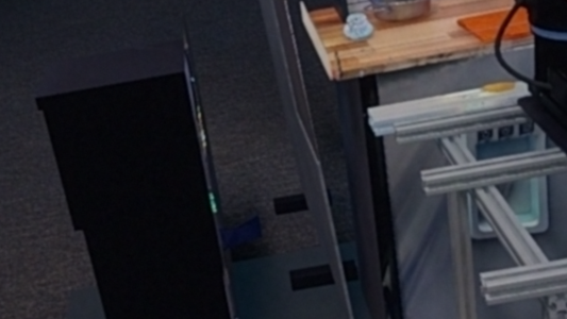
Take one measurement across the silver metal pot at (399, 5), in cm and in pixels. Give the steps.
Physical size ≈ 8.5 cm
Edge pixels: (371, 3), (430, 3)
Size in pixels = 430 − 371 = 59 px
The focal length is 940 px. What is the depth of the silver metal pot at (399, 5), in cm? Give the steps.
Distance = focal length × physical size / size in pixels = 940 × 8.5 / 59 = 135.4 cm
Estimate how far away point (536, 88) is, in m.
1.036
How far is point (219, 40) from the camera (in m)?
3.180
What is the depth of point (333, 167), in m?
2.163
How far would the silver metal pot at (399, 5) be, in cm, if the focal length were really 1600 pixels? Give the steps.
Distance = focal length × physical size / size in pixels = 1600 × 8.5 / 59 = 230.5 cm
